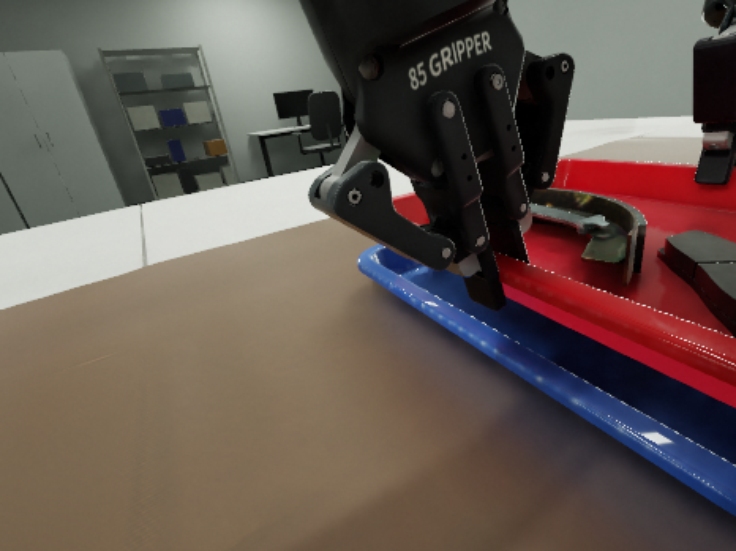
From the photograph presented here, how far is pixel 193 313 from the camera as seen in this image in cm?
36.8

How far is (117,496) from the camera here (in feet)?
0.64

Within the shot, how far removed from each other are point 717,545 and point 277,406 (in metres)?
0.21

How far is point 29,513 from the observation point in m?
0.20

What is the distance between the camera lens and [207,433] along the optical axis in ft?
0.73

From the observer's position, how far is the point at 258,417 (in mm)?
228

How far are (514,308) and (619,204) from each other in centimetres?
10.3

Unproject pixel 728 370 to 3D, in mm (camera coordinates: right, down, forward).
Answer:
(101, 26, 97)

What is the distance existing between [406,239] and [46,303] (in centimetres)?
48.4

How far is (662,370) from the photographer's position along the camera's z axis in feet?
0.45

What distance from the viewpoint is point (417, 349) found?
26.7 cm

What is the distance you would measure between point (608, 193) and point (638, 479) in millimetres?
286

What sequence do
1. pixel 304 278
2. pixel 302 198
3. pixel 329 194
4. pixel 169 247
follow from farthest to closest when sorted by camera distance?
pixel 302 198 → pixel 169 247 → pixel 304 278 → pixel 329 194

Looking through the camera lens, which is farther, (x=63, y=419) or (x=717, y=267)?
(x=63, y=419)

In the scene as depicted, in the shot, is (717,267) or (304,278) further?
(304,278)

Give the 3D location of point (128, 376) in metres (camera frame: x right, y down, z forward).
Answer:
(-0.167, 0.070, 0.288)

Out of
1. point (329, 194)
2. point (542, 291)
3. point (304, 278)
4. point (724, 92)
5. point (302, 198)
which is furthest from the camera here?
point (302, 198)

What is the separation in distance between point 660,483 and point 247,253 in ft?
1.52

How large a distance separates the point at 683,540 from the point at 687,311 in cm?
9.4

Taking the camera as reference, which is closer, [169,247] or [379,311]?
[379,311]

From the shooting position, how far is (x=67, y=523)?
0.19m

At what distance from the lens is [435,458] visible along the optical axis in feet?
0.61

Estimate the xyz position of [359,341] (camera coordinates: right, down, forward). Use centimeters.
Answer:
(-0.4, 4.9, 28.8)
